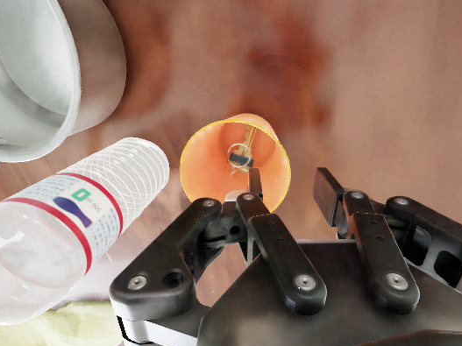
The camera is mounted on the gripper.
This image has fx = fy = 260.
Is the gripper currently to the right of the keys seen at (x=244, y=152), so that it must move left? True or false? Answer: True.
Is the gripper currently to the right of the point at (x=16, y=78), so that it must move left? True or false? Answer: True.
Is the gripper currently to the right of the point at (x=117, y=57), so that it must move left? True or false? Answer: True.
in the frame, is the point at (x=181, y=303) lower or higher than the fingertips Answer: Lower.
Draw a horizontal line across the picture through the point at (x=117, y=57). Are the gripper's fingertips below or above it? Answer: Below.
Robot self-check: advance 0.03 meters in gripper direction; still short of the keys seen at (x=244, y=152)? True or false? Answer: True.
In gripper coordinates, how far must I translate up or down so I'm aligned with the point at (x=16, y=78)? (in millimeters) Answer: Up: 55 millimeters.
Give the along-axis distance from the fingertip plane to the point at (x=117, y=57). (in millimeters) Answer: Approx. 85 millimeters.
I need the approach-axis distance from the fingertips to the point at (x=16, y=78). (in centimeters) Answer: Approx. 11.8 centimeters.
